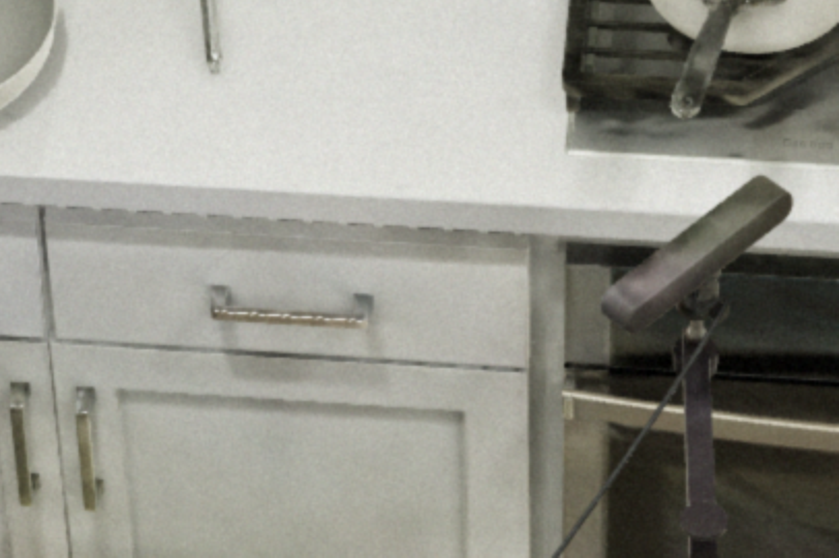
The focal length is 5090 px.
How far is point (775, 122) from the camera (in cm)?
451.7
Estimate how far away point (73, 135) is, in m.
4.57
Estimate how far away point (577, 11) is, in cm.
457.5
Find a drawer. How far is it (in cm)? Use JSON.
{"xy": [133, 294], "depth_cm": 465.7}
